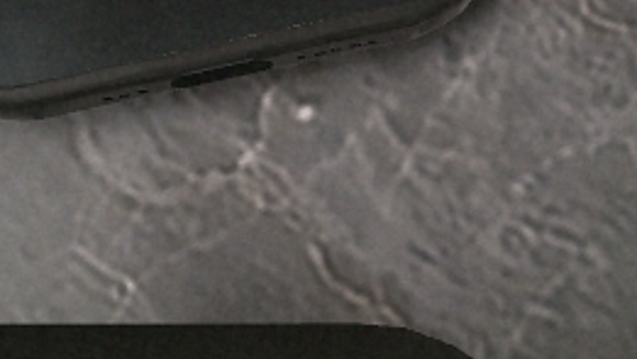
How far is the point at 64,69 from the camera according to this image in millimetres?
158

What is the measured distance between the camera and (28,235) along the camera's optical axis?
16.5cm

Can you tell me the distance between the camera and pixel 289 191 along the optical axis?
0.535ft

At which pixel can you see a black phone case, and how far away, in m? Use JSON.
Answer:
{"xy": [86, 96], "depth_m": 0.158}

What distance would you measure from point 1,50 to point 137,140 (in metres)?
0.020

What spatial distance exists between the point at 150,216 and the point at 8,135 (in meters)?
0.022

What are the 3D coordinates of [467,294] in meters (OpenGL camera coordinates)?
(0.019, -0.014, -0.158)

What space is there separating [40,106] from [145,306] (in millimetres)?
28

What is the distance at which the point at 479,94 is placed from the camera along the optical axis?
0.535ft

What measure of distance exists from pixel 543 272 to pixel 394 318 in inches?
0.77

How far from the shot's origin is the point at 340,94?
0.165 m

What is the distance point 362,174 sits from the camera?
16.2cm

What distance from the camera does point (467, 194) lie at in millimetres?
161

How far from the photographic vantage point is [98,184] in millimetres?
165

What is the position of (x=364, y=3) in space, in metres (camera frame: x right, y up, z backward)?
(0.006, 0.022, -0.156)
